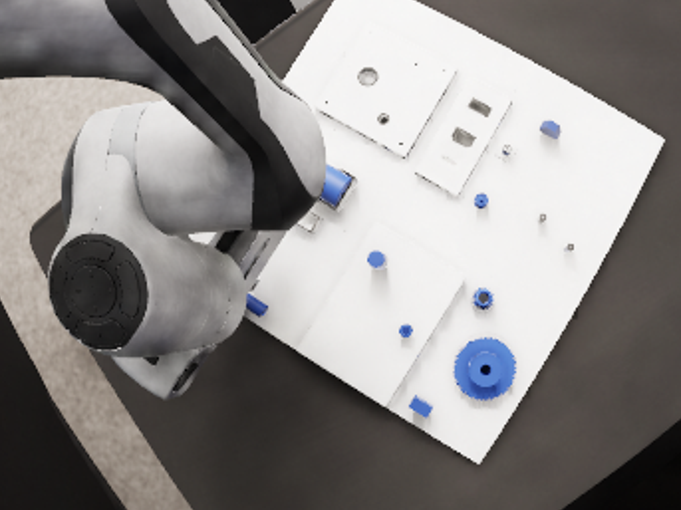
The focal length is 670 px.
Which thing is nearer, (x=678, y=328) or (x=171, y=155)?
(x=171, y=155)

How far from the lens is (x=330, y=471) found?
671mm

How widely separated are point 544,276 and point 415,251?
0.133 meters

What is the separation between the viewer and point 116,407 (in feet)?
4.996

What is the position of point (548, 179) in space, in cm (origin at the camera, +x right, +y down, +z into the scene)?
(21.1, -7.5, 65.3)

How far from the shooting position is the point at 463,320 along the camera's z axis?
65.6cm

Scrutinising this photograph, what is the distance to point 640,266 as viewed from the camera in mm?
638

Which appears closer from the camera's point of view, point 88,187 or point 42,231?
point 88,187

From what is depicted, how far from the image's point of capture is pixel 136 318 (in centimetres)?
37.8

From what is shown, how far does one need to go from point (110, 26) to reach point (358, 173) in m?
0.436

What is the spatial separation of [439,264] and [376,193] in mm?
99

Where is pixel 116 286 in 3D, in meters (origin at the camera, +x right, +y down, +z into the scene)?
(-0.130, 0.019, 0.375)

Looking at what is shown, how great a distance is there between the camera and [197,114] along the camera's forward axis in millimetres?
335

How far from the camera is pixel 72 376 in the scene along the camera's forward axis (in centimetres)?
154.7

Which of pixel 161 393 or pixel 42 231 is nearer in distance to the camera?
pixel 161 393

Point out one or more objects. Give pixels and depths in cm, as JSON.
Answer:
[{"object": "white task board", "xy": [443, 92], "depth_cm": 66.8}, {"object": "large blue disc gear", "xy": [473, 378], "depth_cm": 63.0}]

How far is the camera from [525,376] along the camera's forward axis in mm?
643

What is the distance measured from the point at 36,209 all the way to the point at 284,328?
3.873 feet
